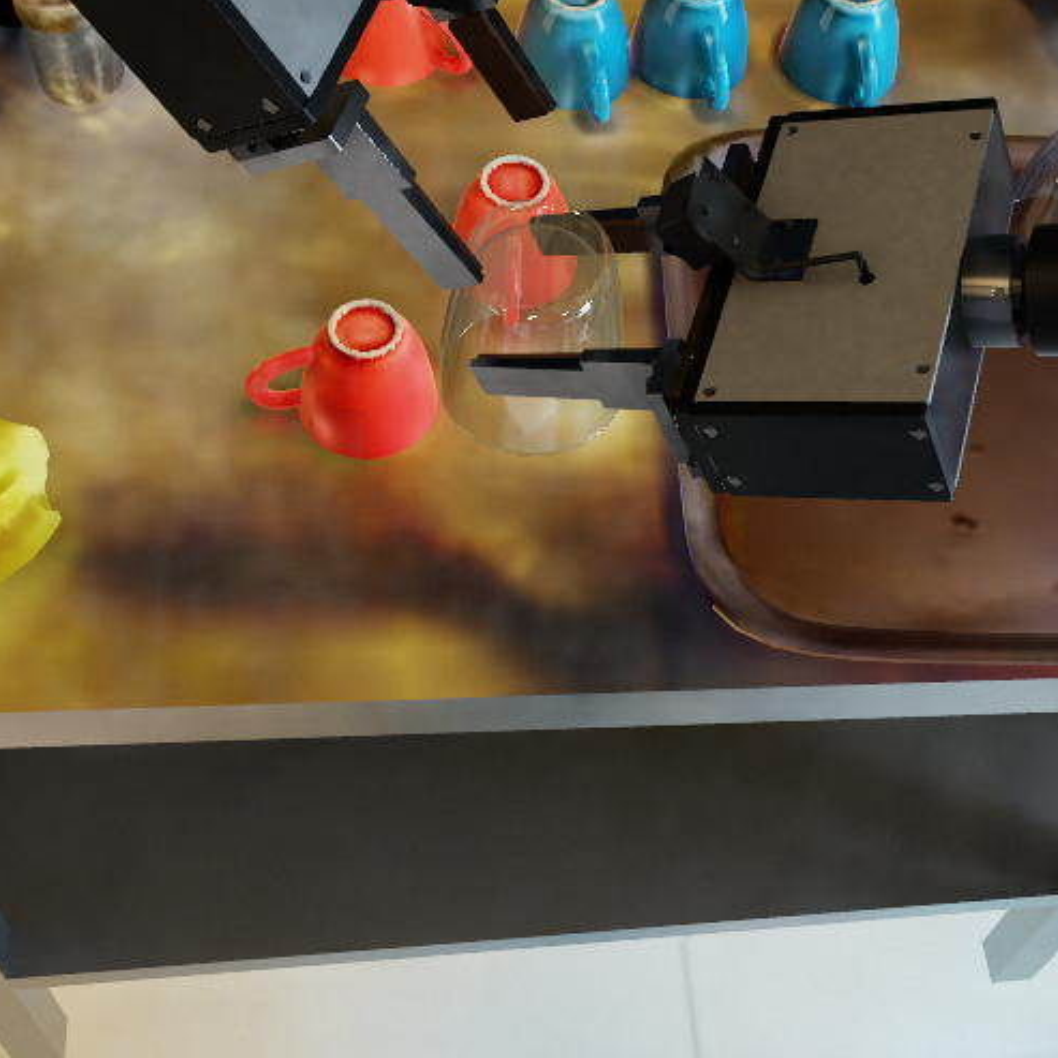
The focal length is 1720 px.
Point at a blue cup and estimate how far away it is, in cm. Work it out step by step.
Pixel: (689, 54)
Edge pixels: (640, 8), (746, 46)
Size in pixels = sqrt((746 - 640)^2 + (46 - 8)^2) = 113 px
Real size ≈ 6.1 cm
Distance from the camera = focal length * real size / size in pixels = 1720 * 6.1 / 113 = 92.8 cm
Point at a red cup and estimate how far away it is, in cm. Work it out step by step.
Pixel: (357, 391)
Edge pixels: (304, 427), (422, 343)
Size in pixels = sqrt((422 - 304)^2 + (427 - 343)^2) = 145 px
Real size ≈ 6.8 cm
Distance from the camera = focal length * real size / size in pixels = 1720 * 6.8 / 145 = 80.7 cm
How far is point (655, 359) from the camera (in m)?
0.57
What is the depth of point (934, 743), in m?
1.32
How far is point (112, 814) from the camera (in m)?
1.24
